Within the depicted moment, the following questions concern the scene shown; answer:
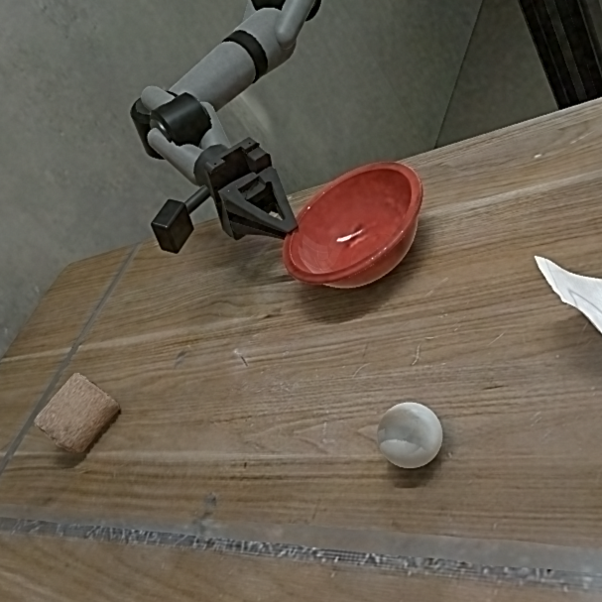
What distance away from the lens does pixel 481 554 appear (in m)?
0.395

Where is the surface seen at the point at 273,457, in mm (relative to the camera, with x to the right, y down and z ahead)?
(-24, 142, 570)

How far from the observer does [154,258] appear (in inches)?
39.99

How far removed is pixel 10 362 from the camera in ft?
3.547

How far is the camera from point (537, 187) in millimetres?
602

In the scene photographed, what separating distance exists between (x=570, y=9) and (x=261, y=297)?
0.760 m

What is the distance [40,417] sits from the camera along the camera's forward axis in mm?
742

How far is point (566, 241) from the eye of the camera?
534 mm

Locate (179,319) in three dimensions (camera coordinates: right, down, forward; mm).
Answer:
(-154, 28, 841)

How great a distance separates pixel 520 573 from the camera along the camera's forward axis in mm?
373

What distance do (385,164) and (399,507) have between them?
36.4cm

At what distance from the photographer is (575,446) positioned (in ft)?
1.335
